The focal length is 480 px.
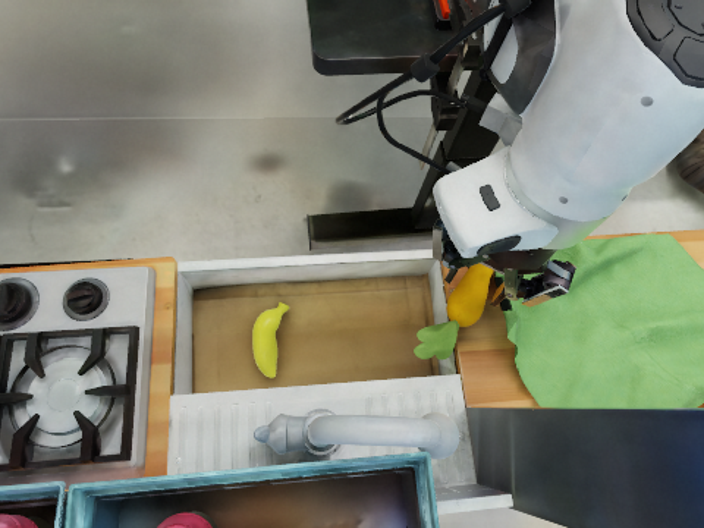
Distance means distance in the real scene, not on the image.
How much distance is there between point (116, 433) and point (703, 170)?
1.42m

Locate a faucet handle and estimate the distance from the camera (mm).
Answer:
[279,424], 465 mm

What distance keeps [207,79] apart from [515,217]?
123.6 cm

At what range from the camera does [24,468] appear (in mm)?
467

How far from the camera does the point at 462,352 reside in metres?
0.56

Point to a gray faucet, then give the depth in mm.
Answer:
(443, 443), 367 mm

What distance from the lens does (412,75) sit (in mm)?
321

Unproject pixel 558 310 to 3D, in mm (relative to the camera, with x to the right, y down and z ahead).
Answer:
(248, 55, 579)

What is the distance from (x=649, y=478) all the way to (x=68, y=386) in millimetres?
513

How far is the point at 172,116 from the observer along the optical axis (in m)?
1.30

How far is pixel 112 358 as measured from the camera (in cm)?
51.8

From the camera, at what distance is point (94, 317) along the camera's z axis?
1.742ft

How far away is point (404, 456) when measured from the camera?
1.190 feet

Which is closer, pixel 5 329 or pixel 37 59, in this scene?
pixel 5 329

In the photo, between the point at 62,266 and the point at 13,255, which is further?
the point at 13,255

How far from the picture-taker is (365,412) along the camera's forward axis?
20.96 inches

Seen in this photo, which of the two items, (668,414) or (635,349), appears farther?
(635,349)

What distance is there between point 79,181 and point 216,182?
1.114ft

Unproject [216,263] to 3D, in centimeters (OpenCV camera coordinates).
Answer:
(-16.6, -0.1, 59.1)
